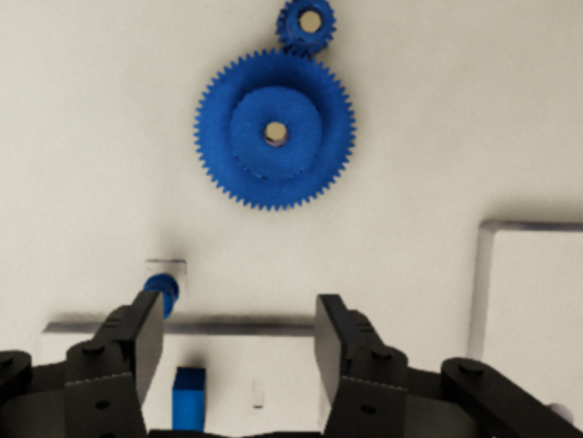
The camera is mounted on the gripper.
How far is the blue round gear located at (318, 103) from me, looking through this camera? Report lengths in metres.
0.180
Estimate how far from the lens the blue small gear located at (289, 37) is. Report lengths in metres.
0.173
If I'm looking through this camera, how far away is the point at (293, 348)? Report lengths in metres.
0.201
